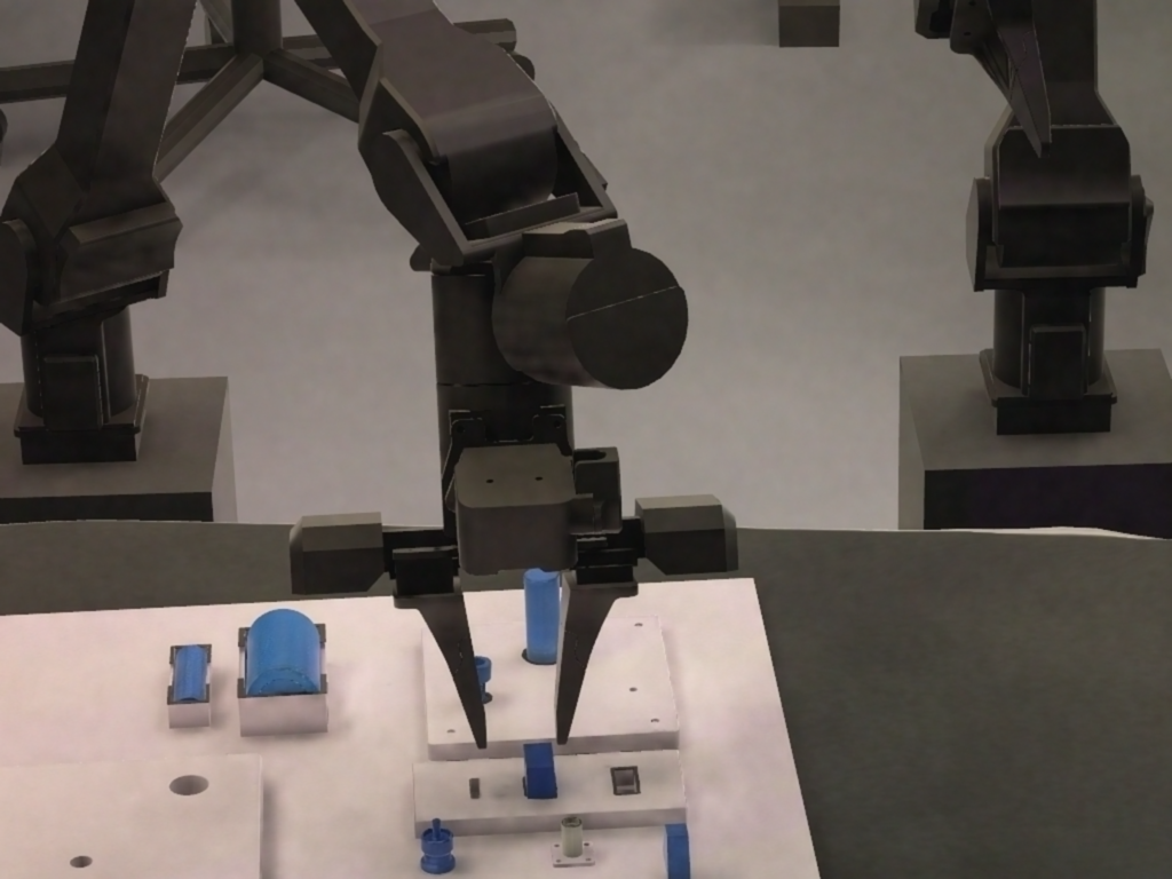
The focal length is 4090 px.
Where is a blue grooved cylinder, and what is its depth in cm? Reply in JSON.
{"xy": [437, 845], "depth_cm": 170.5}
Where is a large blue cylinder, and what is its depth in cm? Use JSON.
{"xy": [272, 634], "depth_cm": 183.8}
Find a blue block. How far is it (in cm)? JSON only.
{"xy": [672, 852], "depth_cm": 168.3}
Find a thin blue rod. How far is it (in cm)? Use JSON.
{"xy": [193, 658], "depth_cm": 185.7}
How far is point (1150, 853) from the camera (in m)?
1.725
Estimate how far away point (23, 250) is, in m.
2.025
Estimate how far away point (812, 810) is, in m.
1.763
